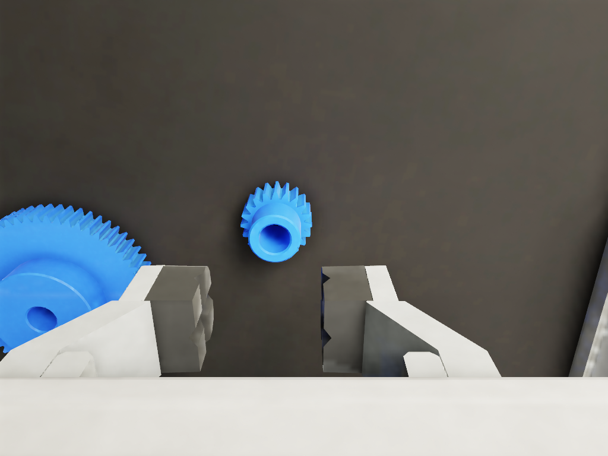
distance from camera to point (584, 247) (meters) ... 0.162
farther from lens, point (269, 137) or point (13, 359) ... point (269, 137)
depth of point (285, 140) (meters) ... 0.147
